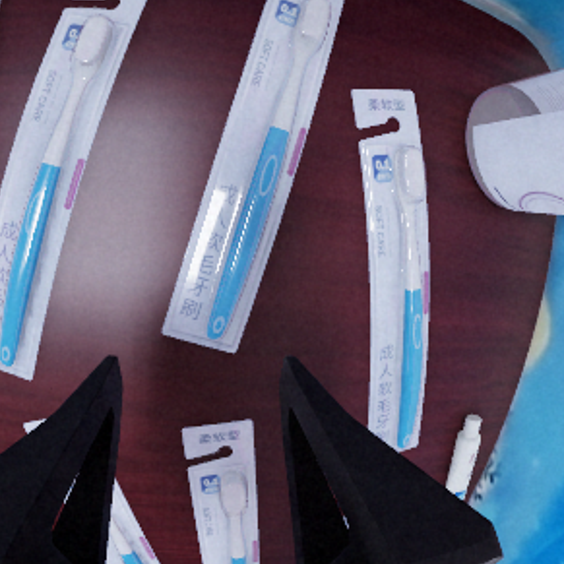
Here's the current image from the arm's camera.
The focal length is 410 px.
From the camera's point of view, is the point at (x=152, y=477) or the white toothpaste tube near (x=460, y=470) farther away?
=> the white toothpaste tube near (x=460, y=470)
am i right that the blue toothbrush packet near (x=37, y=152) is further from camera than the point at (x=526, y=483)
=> no
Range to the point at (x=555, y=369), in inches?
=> 9.9in
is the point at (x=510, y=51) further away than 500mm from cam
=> no
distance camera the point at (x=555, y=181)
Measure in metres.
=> 0.166m
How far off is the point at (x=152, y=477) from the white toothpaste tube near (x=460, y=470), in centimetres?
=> 21.7cm
